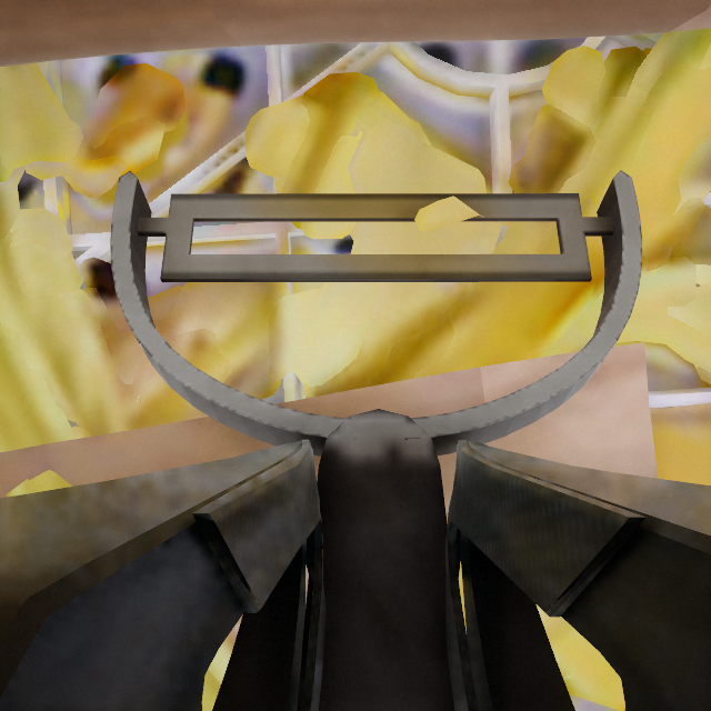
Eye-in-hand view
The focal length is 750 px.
the peeler @ 367,460 or the spot at pixel 266,77 in front = the peeler @ 367,460
the spot at pixel 122,370 or the spot at pixel 513,643 in front = the spot at pixel 513,643
distance camera to the spot at pixel 700,98 = 14 cm
distance from camera to the spot at pixel 650,111 = 14 cm
the spot at pixel 122,370 distance from the peeler @ 367,460 = 6 cm
depth to the spot at pixel 349,362 = 14 cm
the spot at pixel 39,351 camera range = 14 cm
